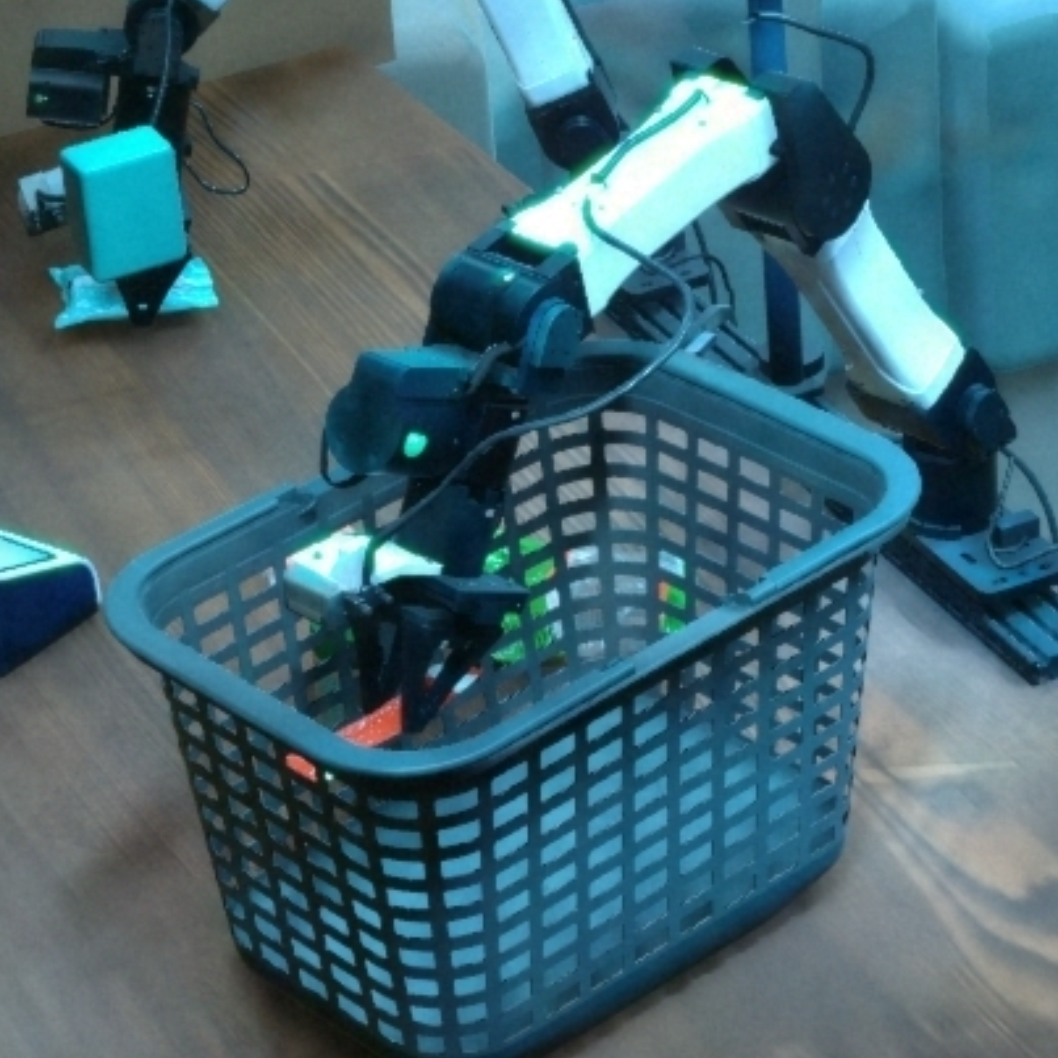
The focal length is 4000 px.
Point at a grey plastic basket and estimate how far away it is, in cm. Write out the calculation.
Pixel: (565, 878)
Endpoints: (210, 853), (873, 587)
Span in pixels = √((873 - 210)² + (853 - 587)²) = 714 px
Physical span ≈ 41.7 cm
Distance = focal length · physical span / span in pixels = 4000 · 41.7 / 714 = 233.6 cm
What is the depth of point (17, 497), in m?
3.019
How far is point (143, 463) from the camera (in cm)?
303.7
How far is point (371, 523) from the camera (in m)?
2.459
